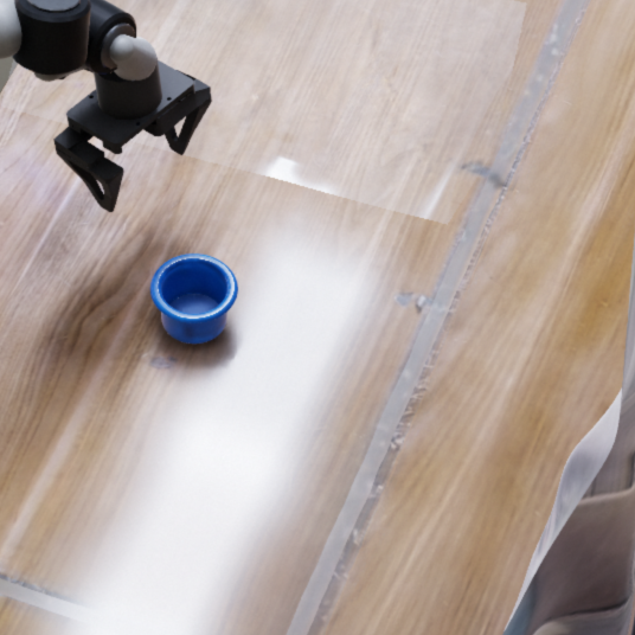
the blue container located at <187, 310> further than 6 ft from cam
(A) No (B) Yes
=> B
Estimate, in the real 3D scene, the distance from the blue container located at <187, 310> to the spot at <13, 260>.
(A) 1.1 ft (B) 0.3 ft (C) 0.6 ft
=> C
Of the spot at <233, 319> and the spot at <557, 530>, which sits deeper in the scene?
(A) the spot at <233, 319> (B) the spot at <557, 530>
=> A
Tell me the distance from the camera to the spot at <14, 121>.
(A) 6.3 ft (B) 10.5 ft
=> B
